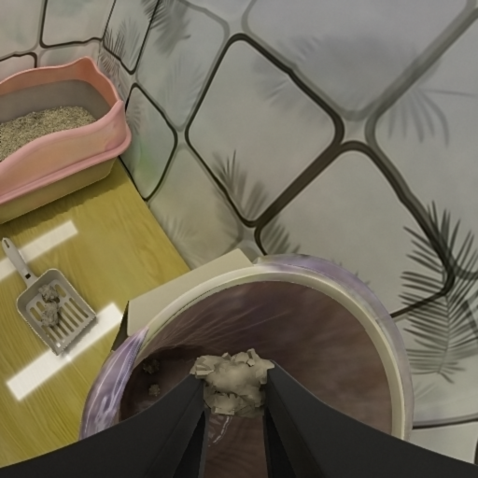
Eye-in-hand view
The separation between the fingertips and the litter scoop @ (23,301) measures 40.7 centimeters.
In this image, the pink litter box @ (53,165) sits on the gripper's left.
Compared with the fingertips, the grey litter clumps @ (52,308) sits off to the side by 28.7 centimeters left.
